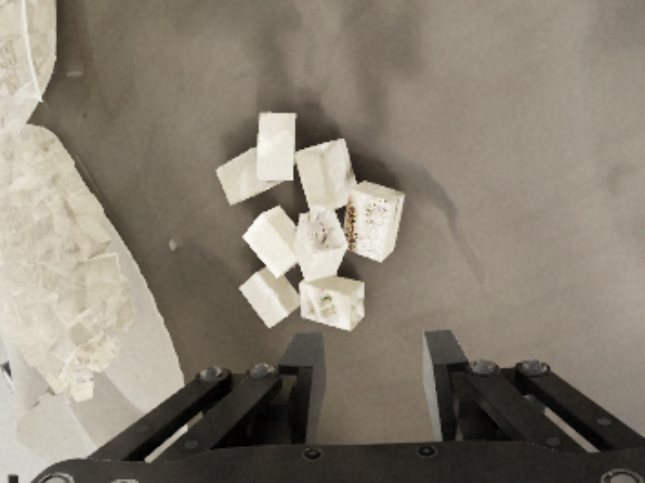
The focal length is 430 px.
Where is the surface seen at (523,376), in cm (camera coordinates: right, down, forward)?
(3.7, 2.6, 7.2)

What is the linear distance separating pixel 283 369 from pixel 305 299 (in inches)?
3.66

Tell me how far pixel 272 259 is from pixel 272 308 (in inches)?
1.00

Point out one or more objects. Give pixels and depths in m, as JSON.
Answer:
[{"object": "loose cream connector block", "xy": [336, 305], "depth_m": 0.178}]

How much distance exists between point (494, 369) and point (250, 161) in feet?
0.43

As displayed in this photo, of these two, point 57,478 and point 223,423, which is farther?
point 223,423

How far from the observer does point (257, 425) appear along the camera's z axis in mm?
72

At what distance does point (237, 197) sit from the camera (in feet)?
0.61

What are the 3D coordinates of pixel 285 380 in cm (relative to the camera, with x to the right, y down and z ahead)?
(-0.8, 2.9, 8.6)

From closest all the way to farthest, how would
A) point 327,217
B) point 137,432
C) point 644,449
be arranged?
point 644,449 < point 137,432 < point 327,217

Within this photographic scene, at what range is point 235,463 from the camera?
51mm

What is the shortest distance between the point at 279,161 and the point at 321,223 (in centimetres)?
2.8

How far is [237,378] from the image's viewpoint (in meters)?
0.09

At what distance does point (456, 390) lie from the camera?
0.08 meters

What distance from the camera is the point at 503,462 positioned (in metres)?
0.05

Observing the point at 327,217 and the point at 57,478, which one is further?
the point at 327,217

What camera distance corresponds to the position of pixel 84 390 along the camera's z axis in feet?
1.10

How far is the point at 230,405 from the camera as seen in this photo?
2.76 inches
